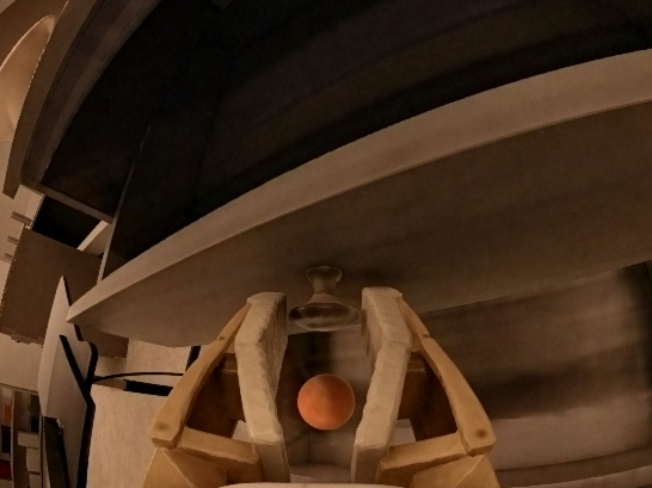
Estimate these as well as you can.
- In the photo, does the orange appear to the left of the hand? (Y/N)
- Y
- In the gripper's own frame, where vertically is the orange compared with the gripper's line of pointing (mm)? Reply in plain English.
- Around 245 mm down, I think.
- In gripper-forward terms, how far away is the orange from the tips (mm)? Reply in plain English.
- Looks like 163 mm.
